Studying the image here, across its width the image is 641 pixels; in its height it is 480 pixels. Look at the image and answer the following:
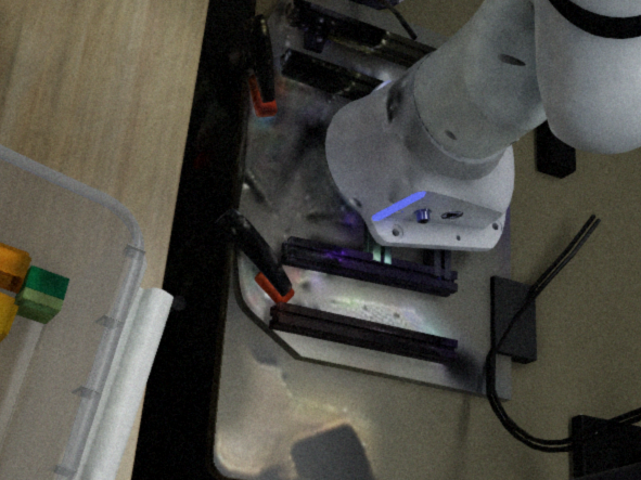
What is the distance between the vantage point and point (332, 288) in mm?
1116

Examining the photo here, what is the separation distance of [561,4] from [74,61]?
0.443 m

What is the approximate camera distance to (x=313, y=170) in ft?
3.789

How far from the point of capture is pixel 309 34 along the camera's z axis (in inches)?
47.03

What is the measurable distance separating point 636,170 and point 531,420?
0.404m

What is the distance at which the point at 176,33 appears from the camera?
1063mm

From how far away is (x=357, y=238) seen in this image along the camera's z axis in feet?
3.780

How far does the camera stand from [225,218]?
3.452ft

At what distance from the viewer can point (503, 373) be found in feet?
3.895

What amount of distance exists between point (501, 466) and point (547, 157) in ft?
1.262

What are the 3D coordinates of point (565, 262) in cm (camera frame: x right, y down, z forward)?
(28.2, 2.6, 125.3)

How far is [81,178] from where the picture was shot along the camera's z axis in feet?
3.154

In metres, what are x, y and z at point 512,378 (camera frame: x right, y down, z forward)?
(0.214, 0.155, 1.207)

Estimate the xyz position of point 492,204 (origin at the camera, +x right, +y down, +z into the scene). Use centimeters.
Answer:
(17.5, -3.6, 111.2)

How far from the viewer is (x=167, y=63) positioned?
1.047m

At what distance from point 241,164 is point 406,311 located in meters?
0.231
